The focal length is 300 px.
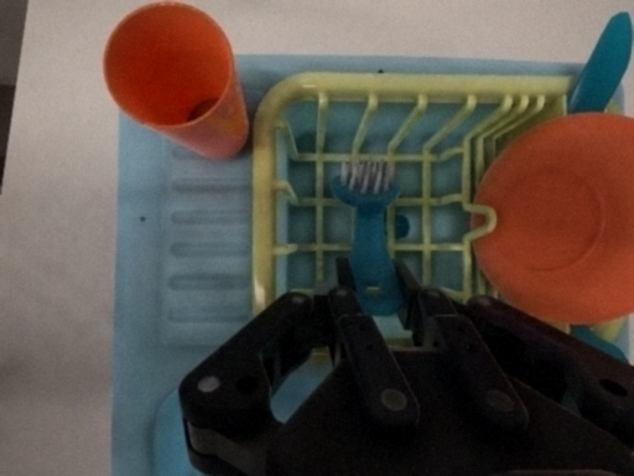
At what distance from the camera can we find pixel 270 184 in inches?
5.67

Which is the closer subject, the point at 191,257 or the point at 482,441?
the point at 482,441

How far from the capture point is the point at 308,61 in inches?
6.05

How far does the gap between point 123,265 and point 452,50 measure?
29.7 centimetres

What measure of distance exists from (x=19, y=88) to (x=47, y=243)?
0.131m

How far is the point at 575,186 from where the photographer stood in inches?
5.16

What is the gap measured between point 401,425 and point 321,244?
0.143 meters

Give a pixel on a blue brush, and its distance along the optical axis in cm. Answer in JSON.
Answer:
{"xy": [372, 265], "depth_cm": 16.2}

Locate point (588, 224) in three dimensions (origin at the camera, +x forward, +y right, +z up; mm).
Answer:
(126, 114, 5)

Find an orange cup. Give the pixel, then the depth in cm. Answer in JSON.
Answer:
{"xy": [191, 66], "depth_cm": 12.3}

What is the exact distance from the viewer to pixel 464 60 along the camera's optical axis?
0.518ft

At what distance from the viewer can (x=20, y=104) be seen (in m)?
0.249

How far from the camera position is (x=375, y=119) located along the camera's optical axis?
0.190 metres

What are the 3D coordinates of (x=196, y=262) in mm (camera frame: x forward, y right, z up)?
(147, -59, -12)

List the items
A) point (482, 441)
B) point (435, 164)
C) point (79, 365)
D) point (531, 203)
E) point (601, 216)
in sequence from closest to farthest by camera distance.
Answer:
1. point (482, 441)
2. point (601, 216)
3. point (531, 203)
4. point (435, 164)
5. point (79, 365)

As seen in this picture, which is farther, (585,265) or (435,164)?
(435,164)

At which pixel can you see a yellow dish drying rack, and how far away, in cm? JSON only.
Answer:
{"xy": [545, 88], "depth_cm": 14.9}

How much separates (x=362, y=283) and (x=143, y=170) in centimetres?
12.3

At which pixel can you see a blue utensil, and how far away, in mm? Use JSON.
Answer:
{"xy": [598, 77], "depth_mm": 139}

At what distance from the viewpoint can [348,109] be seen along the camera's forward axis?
17.7 centimetres

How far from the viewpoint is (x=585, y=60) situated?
26.2 cm
